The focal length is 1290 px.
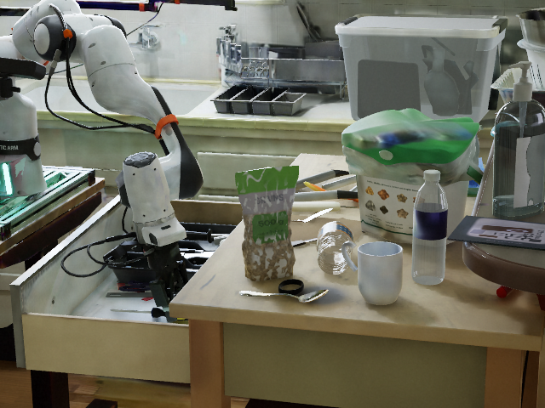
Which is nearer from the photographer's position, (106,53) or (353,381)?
(353,381)

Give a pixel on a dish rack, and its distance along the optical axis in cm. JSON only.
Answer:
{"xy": [325, 73], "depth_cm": 389.5}

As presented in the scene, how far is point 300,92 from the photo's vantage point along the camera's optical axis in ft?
12.965

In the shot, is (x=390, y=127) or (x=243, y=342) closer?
(x=243, y=342)

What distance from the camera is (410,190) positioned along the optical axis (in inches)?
101.07

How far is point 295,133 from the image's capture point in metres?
3.688

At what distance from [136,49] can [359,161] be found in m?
1.770

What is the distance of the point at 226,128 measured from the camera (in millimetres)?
3733

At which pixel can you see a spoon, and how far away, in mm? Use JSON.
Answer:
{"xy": [314, 297], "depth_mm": 2335}

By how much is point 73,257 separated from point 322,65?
4.399ft

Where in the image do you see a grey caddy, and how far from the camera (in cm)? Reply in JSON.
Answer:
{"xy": [282, 99], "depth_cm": 382.9}

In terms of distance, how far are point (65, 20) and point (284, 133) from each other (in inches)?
39.51

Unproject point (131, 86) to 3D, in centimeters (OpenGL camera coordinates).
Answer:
(-30.2, 25.3, -277.3)

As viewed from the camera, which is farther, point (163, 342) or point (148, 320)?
point (148, 320)

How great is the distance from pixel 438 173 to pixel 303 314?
36.2 centimetres

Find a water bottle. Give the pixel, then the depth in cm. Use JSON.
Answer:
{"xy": [434, 233], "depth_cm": 237.0}

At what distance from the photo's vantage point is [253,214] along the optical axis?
2397mm

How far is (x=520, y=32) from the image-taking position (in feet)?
12.872

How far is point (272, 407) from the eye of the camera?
242.0cm

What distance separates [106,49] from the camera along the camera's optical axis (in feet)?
9.125

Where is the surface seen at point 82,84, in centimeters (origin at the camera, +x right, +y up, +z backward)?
(-63.0, 39.6, -428.1)
